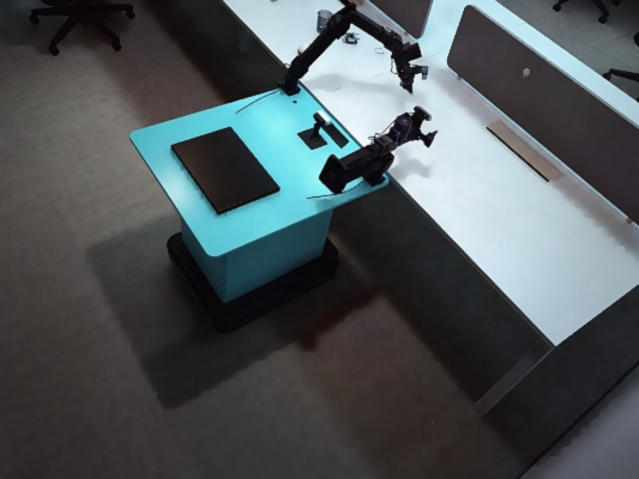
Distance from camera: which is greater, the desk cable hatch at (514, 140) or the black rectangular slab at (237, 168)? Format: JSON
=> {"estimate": "desk cable hatch"}
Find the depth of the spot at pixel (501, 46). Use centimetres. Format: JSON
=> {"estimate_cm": 231}
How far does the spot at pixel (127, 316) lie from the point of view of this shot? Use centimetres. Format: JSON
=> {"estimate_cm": 249}
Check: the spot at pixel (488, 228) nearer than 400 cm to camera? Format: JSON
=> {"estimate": true}
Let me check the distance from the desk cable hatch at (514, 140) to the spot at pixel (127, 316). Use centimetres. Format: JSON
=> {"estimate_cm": 191}
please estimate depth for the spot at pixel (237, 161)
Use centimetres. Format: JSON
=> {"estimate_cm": 206}
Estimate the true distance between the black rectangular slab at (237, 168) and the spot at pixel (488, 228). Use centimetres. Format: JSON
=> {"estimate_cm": 97}
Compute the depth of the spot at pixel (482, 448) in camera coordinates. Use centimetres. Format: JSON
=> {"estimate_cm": 231}
